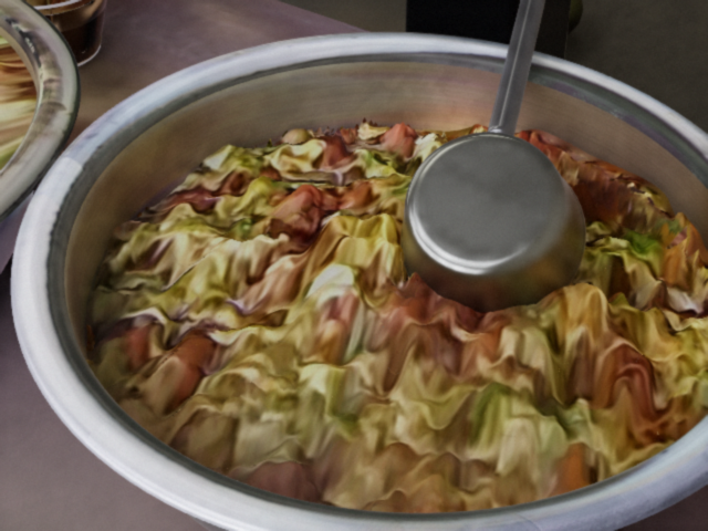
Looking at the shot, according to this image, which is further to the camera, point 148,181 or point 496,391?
point 148,181

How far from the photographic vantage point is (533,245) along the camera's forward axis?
2.963ft

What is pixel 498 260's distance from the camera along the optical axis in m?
0.903

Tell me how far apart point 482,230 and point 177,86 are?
11.20 inches

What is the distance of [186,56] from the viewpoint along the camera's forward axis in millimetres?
1388

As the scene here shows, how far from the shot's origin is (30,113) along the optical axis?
1.065 metres

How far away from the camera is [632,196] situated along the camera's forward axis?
3.397 ft

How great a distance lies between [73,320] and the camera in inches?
35.72

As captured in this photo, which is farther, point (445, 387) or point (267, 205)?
point (267, 205)

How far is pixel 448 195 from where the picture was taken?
92.6 centimetres

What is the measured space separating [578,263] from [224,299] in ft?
0.820

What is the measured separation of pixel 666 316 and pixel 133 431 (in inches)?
15.21

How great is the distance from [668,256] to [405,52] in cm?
27.2

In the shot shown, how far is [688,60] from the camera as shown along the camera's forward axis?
9.054 feet

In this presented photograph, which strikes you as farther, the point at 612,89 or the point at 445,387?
the point at 612,89

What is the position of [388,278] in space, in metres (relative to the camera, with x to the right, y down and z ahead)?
(0.025, 0.009, 0.974)

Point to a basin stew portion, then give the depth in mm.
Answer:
[360,200], 1046 mm

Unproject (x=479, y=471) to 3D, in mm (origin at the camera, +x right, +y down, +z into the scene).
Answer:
(78, 128, 849)
